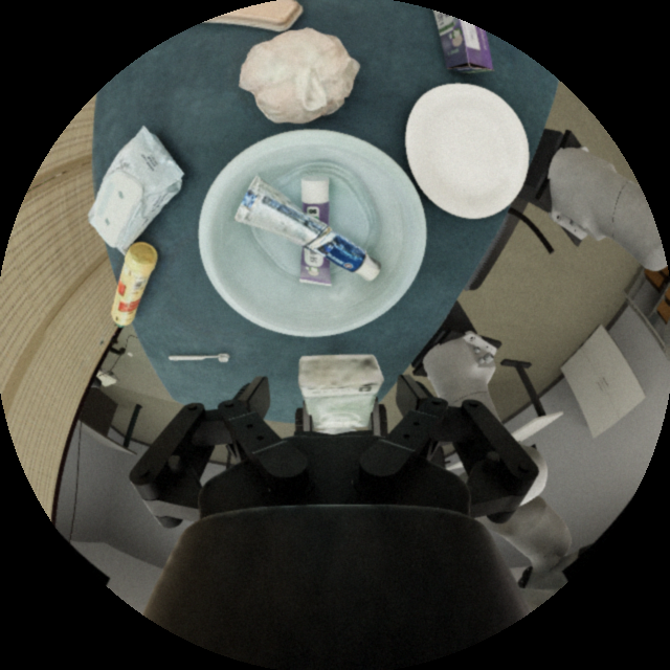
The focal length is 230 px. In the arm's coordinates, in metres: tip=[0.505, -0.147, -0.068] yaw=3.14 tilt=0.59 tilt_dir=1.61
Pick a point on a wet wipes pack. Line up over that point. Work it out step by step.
Wet wipes pack: pixel (157, 177)
Where the gripper would land: (331, 362)
Offset right in the image ≈ -0.212 m
Offset up in the image ≈ 0.138 m
Image right, in the arm's axes = (cos(yaw), sin(yaw)) = (cos(3.14), sin(3.14)) = (-1.000, 0.002)
Image up, in the arm's axes = (-sin(yaw), cos(yaw)) = (-0.002, -1.000)
Move = offset right * image right + offset up * image up = -0.212 * (-1.000, 0.002) + 0.138 * (-0.002, -1.000) = (0.212, -0.138) m
Target = tip + move = (0.505, -0.147) + (0.212, -0.138) = (0.717, -0.285) m
Distance to move = sqrt(0.212^2 + (-0.138)^2) = 0.253 m
Lined up already (within 0.02 m)? 0.253 >= 0.02, so no
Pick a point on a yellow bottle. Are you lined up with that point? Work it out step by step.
Yellow bottle: pixel (131, 285)
Where the gripper would land: (331, 362)
Offset right in the image ≈ -0.335 m
Offset up in the image ≈ -0.013 m (as if seen from straight overhead; perspective puts the point's pixel above the landing spot)
Image right, in the arm's axes = (cos(yaw), sin(yaw)) = (cos(3.14), sin(3.14)) = (-1.000, 0.002)
Image up, in the arm's axes = (-sin(yaw), cos(yaw)) = (-0.002, -1.000)
Move = offset right * image right + offset up * image up = -0.335 * (-1.000, 0.002) + (-0.013) * (-0.002, -1.000) = (0.335, 0.012) m
Target = tip + move = (0.505, -0.147) + (0.335, 0.012) = (0.840, -0.135) m
Distance to move = sqrt(0.335^2 + 0.012^2) = 0.335 m
Lined up (within 0.02 m)? 0.335 >= 0.02, so no
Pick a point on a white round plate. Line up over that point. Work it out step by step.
White round plate: pixel (467, 168)
Where the gripper would land: (331, 362)
Offset right in the image ≈ 0.201 m
Offset up in the image ≈ 0.130 m
Image right, in the arm's axes = (cos(yaw), sin(yaw)) = (cos(3.14), sin(3.14)) = (-1.000, 0.002)
Image up, in the arm's axes = (-sin(yaw), cos(yaw)) = (-0.002, -1.000)
Move = offset right * image right + offset up * image up = 0.201 * (-1.000, 0.002) + 0.130 * (-0.002, -1.000) = (-0.201, -0.130) m
Target = tip + move = (0.505, -0.147) + (-0.201, -0.130) = (0.304, -0.277) m
Distance to move = sqrt((-0.201)^2 + (-0.130)^2) = 0.239 m
Lined up already (within 0.02 m)? 0.239 >= 0.02, so no
